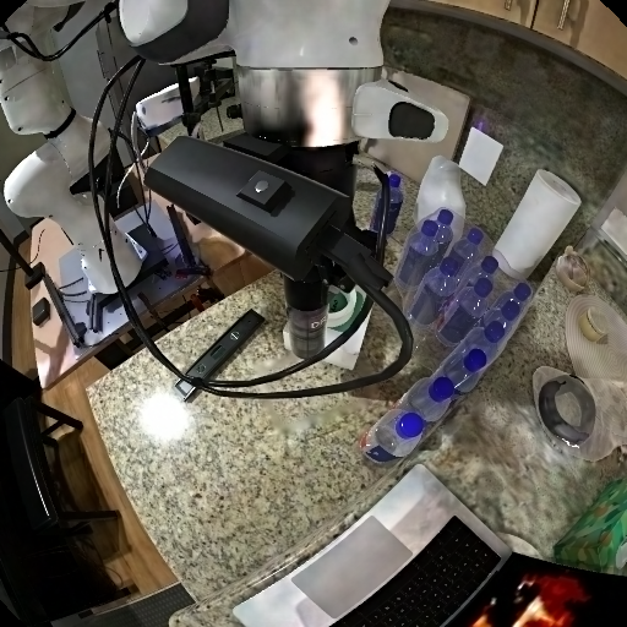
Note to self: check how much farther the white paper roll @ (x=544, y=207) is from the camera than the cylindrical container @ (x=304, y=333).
146 mm more distance.
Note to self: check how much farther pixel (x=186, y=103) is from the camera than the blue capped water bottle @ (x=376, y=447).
177 mm more distance.
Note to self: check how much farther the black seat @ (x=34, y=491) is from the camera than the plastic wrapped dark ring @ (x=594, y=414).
273 mm more distance.
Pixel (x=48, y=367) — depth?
About 536 mm.
